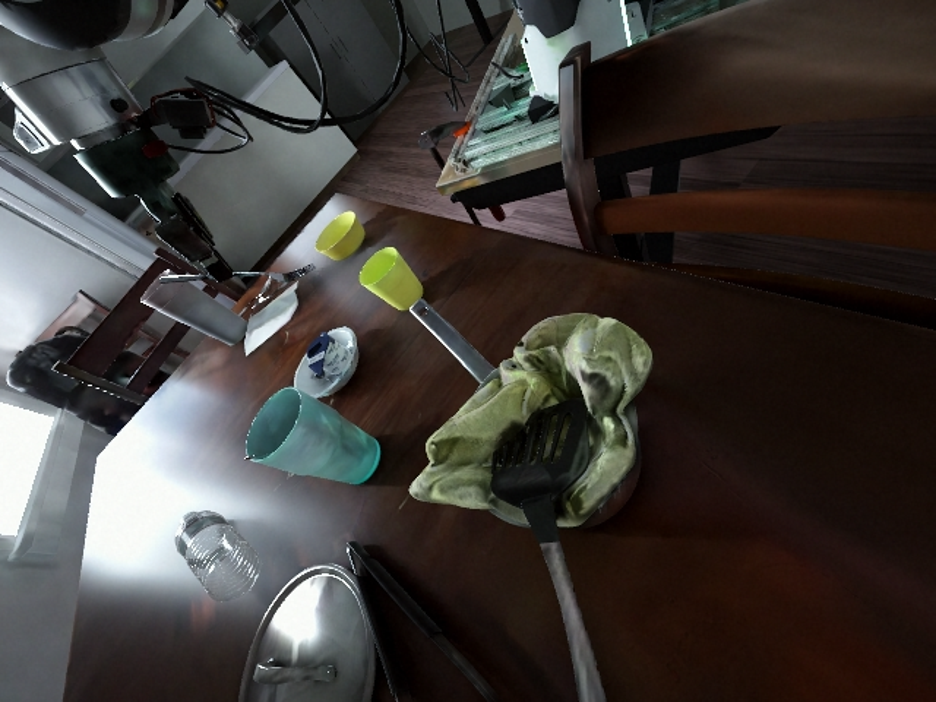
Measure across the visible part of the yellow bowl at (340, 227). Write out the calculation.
True size ~ 10.1 cm
Edge pixels: (325, 254), (358, 221)
Size in the image = sqrt((358 - 325)**2 + (254 - 221)**2) = 47 px
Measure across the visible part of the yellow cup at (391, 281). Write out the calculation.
True size ~ 6.6 cm
Edge pixels: (378, 295), (407, 265)
Size in the image = sqrt((407 - 378)**2 + (295 - 265)**2) = 42 px
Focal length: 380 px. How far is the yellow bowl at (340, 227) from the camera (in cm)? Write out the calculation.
Distance = focal length * true size / size in the image = 380 * 10.1 / 47 = 81.7 cm
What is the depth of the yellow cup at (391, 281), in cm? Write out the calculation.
Distance = focal length * true size / size in the image = 380 * 6.6 / 42 = 59.7 cm
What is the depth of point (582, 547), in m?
0.325
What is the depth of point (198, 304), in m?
0.853
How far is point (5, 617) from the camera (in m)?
1.102
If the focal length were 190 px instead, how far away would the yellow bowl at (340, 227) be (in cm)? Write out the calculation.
Distance = focal length * true size / size in the image = 190 * 10.1 / 47 = 40.8 cm
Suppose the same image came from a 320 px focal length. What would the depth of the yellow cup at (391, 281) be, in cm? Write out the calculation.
Distance = focal length * true size / size in the image = 320 * 6.6 / 42 = 50.3 cm
